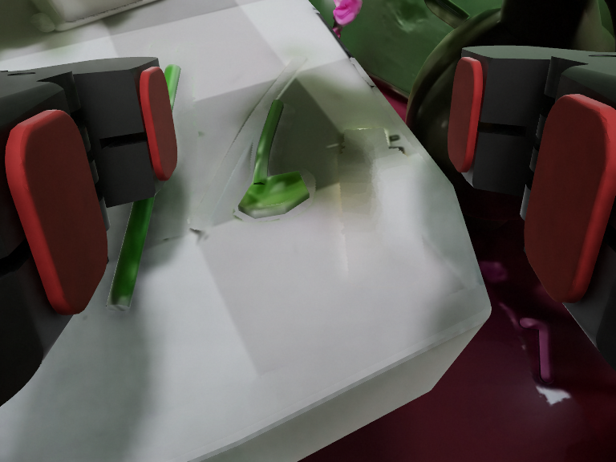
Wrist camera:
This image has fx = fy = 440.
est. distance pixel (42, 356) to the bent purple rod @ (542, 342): 44.7 centimetres
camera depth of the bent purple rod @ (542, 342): 41.9 centimetres
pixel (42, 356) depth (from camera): 7.0 centimetres
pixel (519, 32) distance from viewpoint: 33.3 centimetres
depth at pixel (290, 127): 21.5 centimetres
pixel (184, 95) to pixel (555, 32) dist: 26.9 centimetres
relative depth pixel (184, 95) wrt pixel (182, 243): 5.4 centimetres
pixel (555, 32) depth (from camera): 31.9 centimetres
